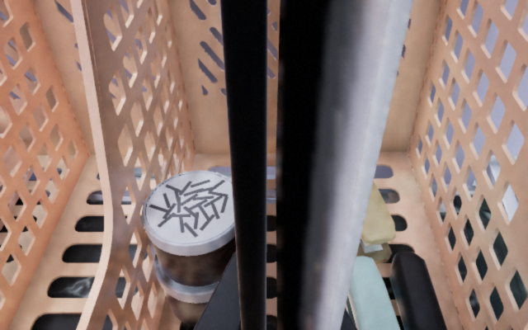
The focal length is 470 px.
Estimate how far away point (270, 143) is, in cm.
34.6
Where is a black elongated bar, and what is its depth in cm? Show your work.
Pixel: (405, 279)
Opposite edges: (396, 299), (433, 287)
Span in pixels = √((433 - 396)² + (299 - 287)²) = 39 px
Physical span ≈ 2.0 cm
Distance = focal length × physical span / span in pixels = 470 × 2.0 / 39 = 24.1 cm
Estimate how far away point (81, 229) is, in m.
0.307
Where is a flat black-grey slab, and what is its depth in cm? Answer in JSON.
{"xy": [330, 117], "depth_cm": 4.6}
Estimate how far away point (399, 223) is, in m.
0.303
